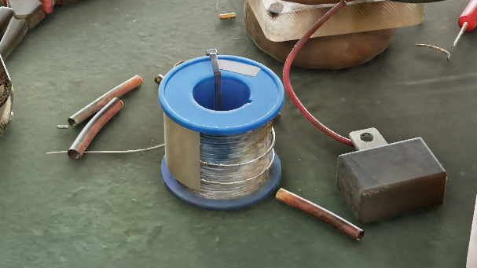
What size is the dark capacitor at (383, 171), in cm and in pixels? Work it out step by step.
Real size ~ 4.1 cm
Edges: (336, 183), (436, 158)
Apparent size = sqrt((436 - 336)**2 + (183 - 158)**2) = 103 px
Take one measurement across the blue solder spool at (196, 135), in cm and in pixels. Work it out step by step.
Real size ~ 6.0 cm
Edges: (169, 191), (235, 55)
Apparent size = sqrt((235 - 169)**2 + (191 - 55)**2) = 151 px
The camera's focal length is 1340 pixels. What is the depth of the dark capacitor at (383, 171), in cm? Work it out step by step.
Distance = focal length * real size / apparent size = 1340 * 4.1 / 103 = 53.3 cm
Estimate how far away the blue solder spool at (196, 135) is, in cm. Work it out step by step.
Distance = focal length * real size / apparent size = 1340 * 6.0 / 151 = 53.2 cm
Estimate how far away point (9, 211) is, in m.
0.519
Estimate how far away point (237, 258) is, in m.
0.505
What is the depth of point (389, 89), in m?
0.589
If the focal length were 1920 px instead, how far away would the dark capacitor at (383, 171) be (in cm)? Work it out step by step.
Distance = focal length * real size / apparent size = 1920 * 4.1 / 103 = 76.4 cm
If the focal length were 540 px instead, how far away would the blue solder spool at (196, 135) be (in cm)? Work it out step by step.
Distance = focal length * real size / apparent size = 540 * 6.0 / 151 = 21.5 cm
